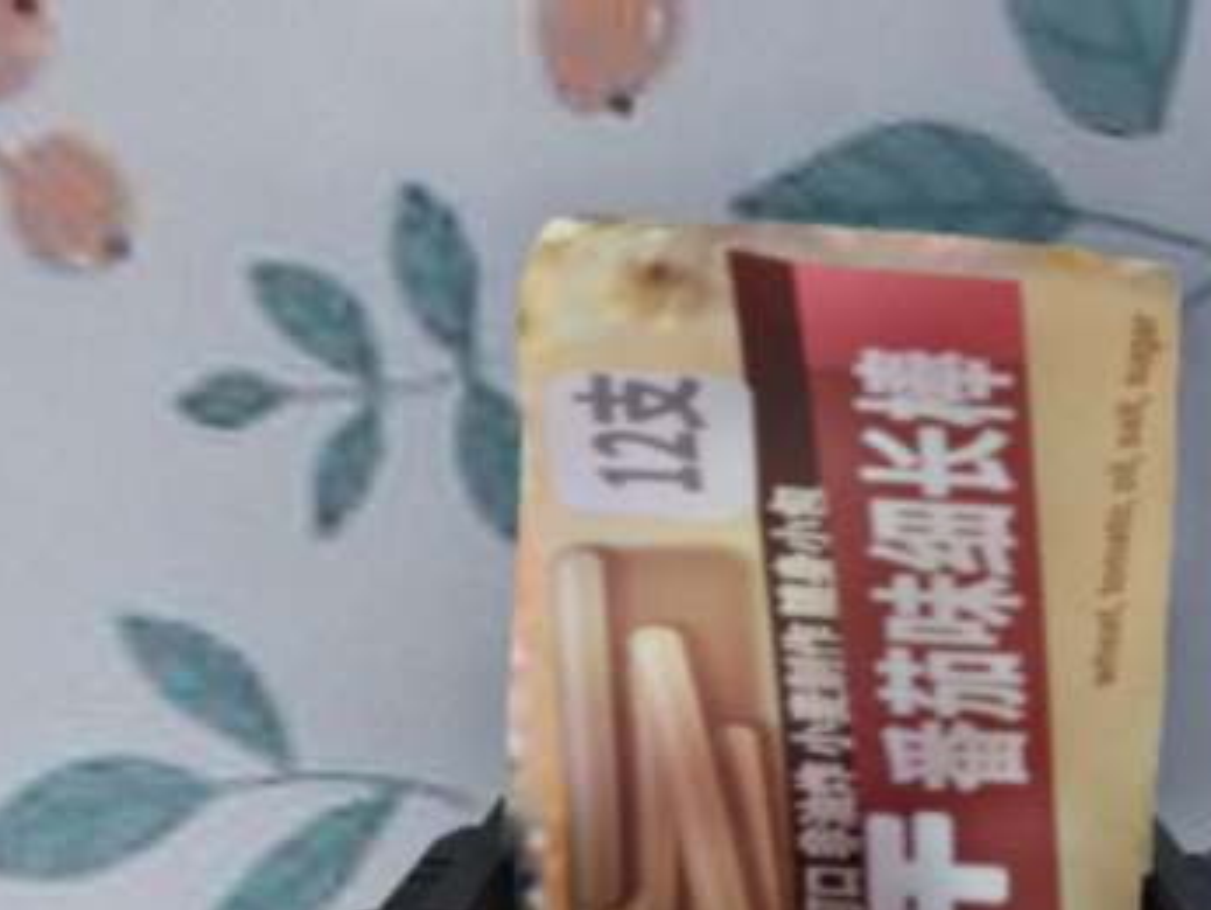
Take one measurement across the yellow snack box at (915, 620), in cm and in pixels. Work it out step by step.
Physical size ≈ 6.9 cm
Edge pixels: (514, 609), (1164, 628)
Apparent size = √((1164 − 514)² + (628 − 609)²) = 650 px
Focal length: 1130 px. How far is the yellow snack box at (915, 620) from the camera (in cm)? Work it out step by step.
Distance = focal length × physical size / apparent size = 1130 × 6.9 / 650 = 12.0 cm
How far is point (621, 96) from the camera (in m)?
0.171
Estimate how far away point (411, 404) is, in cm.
17.7
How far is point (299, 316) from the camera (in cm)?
17.7
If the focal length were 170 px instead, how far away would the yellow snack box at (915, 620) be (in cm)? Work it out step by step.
Distance = focal length × physical size / apparent size = 170 × 6.9 / 650 = 1.8 cm
